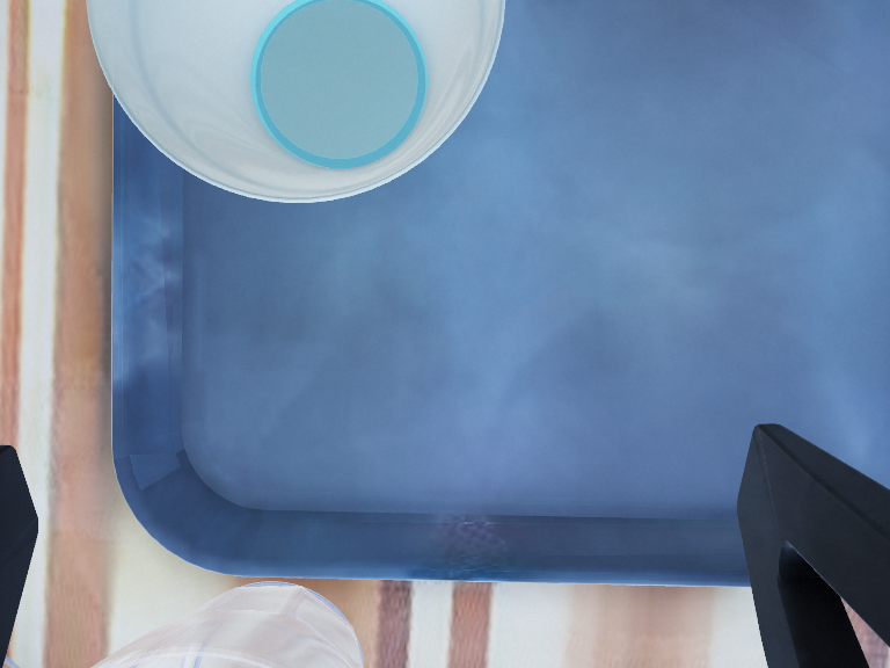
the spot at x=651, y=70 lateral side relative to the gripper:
right
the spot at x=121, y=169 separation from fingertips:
15 cm
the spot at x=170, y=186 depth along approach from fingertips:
13 cm
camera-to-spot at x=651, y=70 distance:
24 cm
